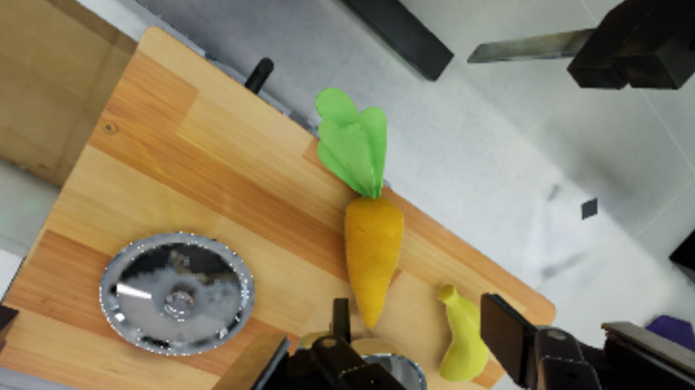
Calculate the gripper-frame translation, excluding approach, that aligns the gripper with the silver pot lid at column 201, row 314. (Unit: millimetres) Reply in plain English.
132 millimetres to the left and 42 millimetres down, roughly.

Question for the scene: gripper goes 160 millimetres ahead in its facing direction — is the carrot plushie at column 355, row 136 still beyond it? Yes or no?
No

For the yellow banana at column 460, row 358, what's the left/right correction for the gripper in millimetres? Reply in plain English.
Should be 66 millimetres to the right.

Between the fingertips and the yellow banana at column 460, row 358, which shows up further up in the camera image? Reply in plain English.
In the camera image, the fingertips appear further up.

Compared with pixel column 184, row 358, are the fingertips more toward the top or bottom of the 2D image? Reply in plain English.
The fingertips are nearer the top of the 2D image than pixel column 184, row 358.

